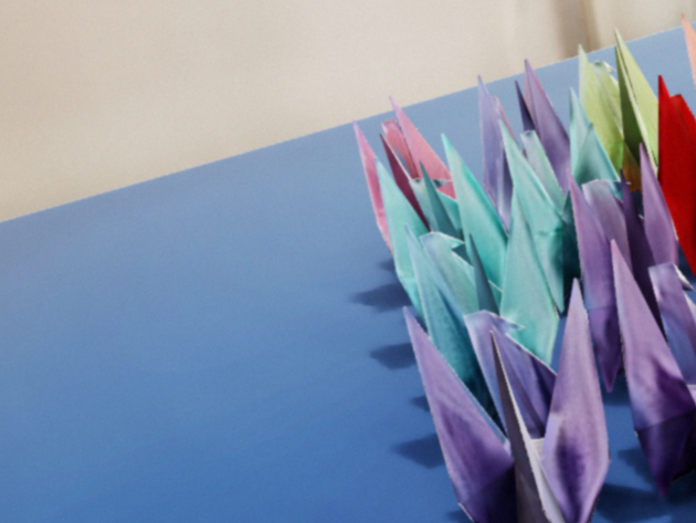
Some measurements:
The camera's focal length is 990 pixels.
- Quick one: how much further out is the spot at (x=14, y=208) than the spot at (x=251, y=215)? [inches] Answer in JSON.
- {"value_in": 8.0}
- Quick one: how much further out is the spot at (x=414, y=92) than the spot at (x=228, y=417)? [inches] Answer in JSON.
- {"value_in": 13.6}
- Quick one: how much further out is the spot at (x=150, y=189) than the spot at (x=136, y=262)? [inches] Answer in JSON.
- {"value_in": 3.8}
